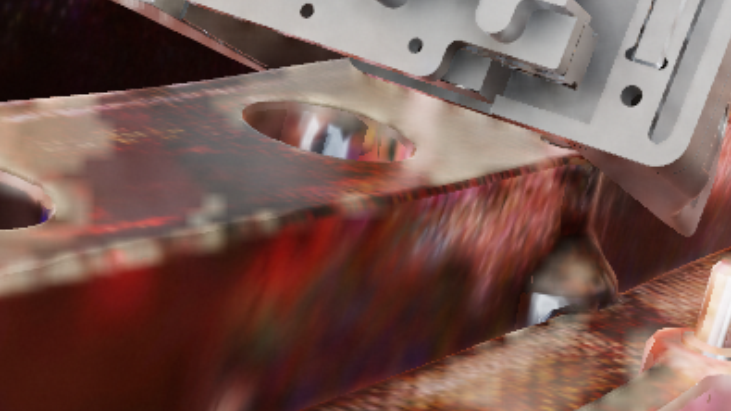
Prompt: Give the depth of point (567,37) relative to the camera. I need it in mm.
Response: ~273 millimeters

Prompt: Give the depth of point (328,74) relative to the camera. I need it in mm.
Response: ~339 millimeters

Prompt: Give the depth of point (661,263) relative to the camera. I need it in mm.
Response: ~375 millimeters

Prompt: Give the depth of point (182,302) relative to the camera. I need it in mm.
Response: ~238 millimeters

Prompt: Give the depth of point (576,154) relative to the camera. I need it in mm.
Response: ~325 millimeters

